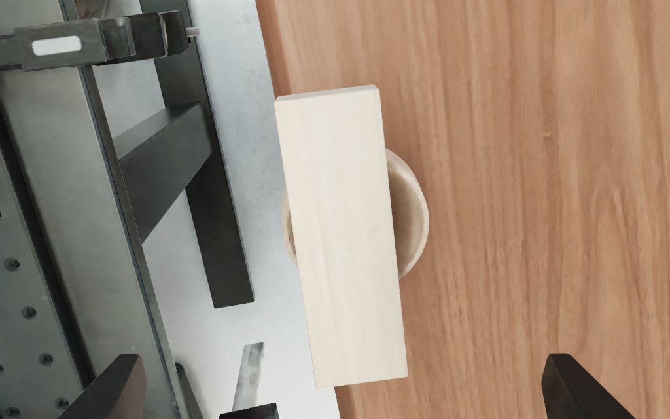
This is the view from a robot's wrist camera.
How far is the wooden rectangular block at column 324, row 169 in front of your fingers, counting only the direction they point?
Roughly 0.059 m ahead of the tips.
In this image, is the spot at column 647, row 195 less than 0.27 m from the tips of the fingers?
yes
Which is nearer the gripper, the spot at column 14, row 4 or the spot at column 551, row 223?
That's the spot at column 551, row 223.
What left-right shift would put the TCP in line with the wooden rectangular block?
Approximately 0.005 m to the left.
